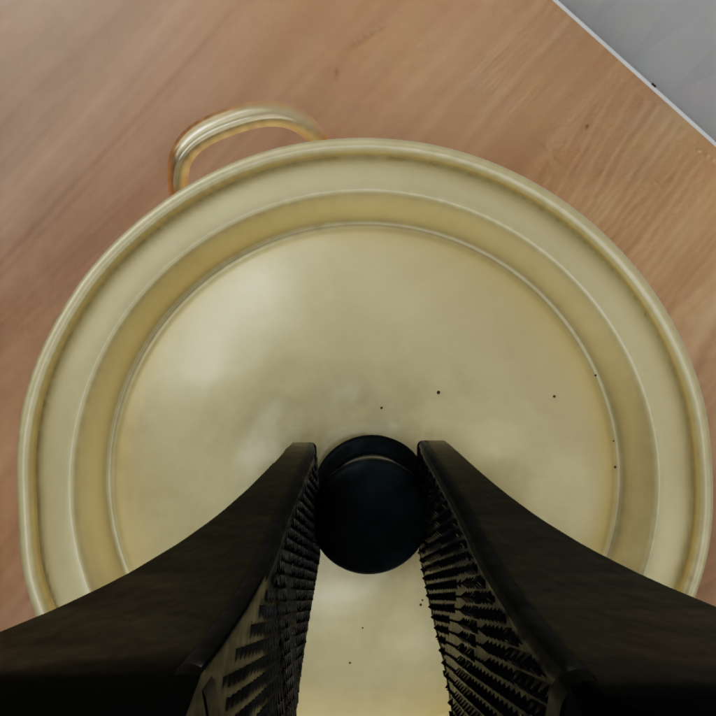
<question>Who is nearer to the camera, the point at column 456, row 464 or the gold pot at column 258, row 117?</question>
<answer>The point at column 456, row 464.</answer>
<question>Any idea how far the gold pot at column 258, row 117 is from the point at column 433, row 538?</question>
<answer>117 mm.</answer>
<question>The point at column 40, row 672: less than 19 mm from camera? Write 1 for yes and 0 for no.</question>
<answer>0</answer>
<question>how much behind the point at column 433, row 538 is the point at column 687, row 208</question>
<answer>139 mm.</answer>
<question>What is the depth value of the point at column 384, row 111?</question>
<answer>224 mm.</answer>
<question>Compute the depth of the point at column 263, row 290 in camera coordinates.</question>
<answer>119 mm.</answer>
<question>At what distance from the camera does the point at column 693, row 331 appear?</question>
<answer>223 mm.</answer>
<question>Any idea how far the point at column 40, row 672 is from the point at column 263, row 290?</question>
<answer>95 mm.</answer>
